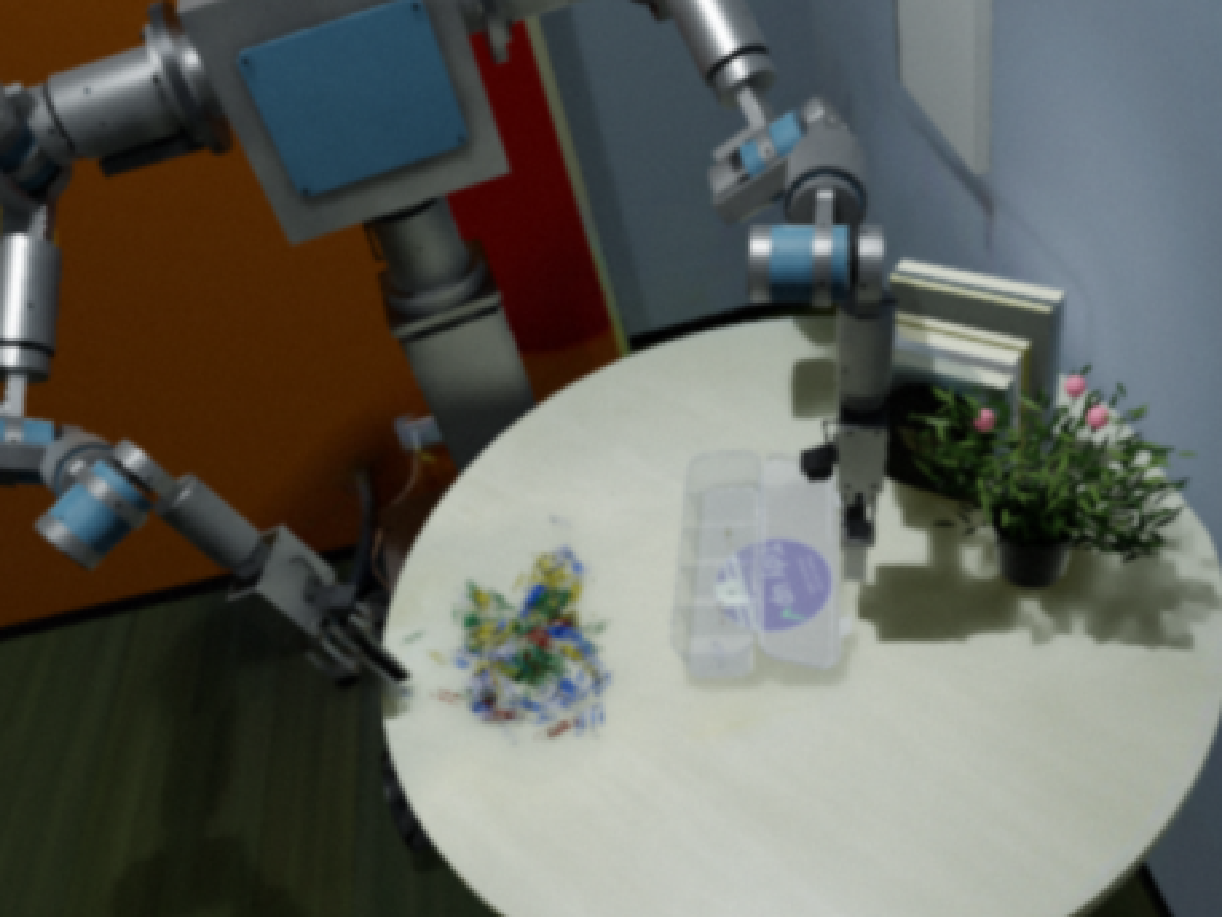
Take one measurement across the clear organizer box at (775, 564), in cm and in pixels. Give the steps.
Actual size ≈ 17.2 cm
Endpoints: (678, 564), (838, 564)
Size in pixels = 838 - 678 = 160 px
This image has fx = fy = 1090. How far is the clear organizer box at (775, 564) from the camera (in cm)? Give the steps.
Depth = focal length × actual size / size in pixels = 1090 × 17.2 / 160 = 117.2 cm
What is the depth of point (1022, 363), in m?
1.094
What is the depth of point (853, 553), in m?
1.064
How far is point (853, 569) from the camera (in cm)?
108.3
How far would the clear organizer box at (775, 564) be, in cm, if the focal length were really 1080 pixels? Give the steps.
Depth = focal length × actual size / size in pixels = 1080 × 17.2 / 160 = 116.1 cm
